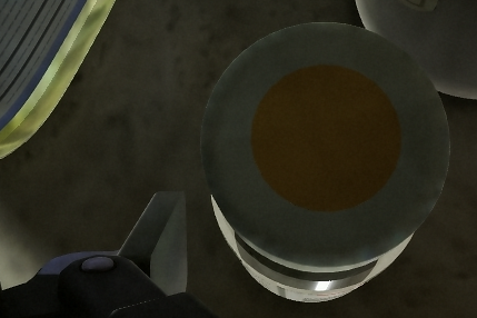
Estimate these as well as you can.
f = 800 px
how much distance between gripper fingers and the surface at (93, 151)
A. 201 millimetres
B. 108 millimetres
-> B
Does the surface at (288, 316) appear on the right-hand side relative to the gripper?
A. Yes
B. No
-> B
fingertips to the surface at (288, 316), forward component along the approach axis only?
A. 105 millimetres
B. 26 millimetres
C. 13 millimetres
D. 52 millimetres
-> D
